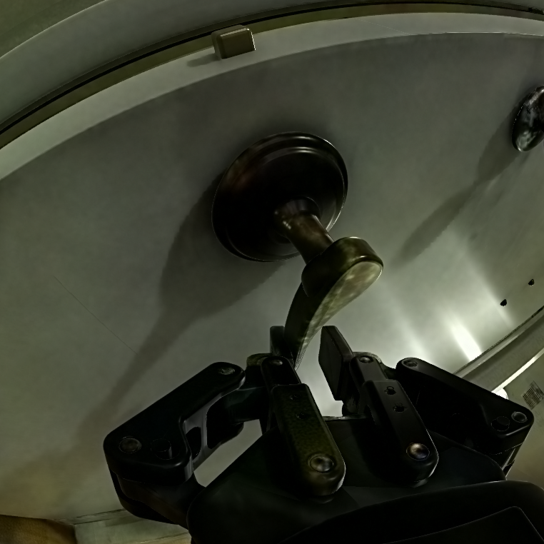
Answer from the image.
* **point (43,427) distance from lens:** 0.227 m
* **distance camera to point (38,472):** 0.315 m
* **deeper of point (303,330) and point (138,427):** Point (303,330)
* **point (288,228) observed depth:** 0.127 m
